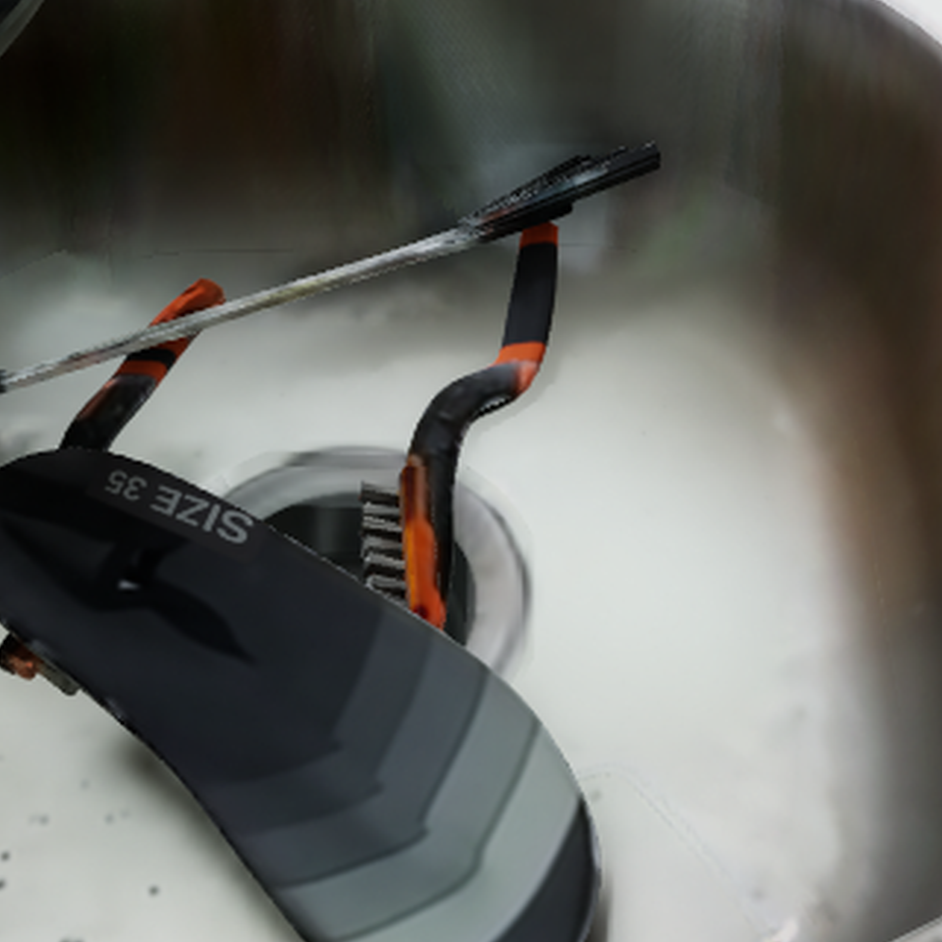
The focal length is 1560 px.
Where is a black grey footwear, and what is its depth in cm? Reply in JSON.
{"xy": [115, 582], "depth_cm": 43.7}
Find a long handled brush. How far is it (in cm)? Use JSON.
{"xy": [553, 198], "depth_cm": 49.5}
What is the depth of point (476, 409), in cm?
49.2
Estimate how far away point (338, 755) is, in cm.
40.5
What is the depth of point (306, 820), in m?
0.39
